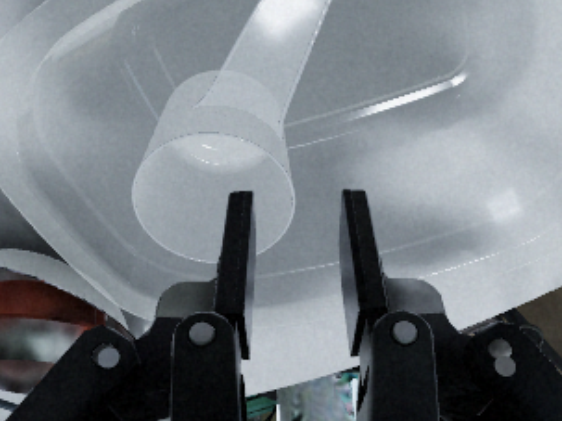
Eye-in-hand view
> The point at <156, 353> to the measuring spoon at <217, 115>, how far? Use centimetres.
6.4
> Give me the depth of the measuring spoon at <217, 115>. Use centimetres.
12.0
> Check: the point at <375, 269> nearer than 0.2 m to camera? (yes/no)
Yes
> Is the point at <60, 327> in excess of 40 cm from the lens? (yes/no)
No
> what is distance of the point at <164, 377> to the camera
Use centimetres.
8.2
